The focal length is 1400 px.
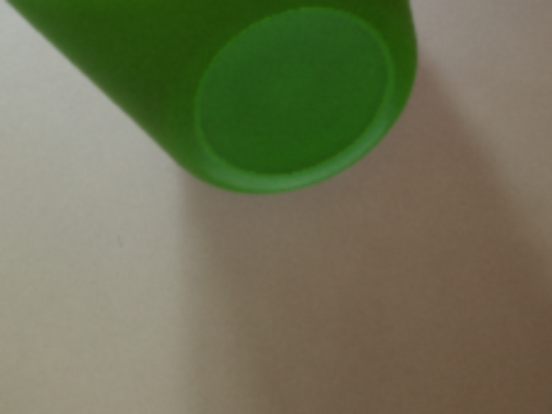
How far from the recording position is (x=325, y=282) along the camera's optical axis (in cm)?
27.0

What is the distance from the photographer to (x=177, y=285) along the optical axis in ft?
0.920

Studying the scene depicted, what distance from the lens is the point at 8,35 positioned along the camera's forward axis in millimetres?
335

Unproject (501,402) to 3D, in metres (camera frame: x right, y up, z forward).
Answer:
(0.038, -0.033, 0.246)

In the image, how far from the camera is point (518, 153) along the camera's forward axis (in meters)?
0.271

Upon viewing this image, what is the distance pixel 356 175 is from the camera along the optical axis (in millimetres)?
280

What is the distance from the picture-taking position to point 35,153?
1.023 feet

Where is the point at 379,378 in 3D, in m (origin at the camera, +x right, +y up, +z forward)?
(0.018, -0.031, 0.256)

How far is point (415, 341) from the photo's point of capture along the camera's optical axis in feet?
0.844

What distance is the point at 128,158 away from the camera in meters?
0.302

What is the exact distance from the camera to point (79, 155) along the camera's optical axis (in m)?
0.307

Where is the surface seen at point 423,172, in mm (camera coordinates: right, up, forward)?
(29, 7, 276)
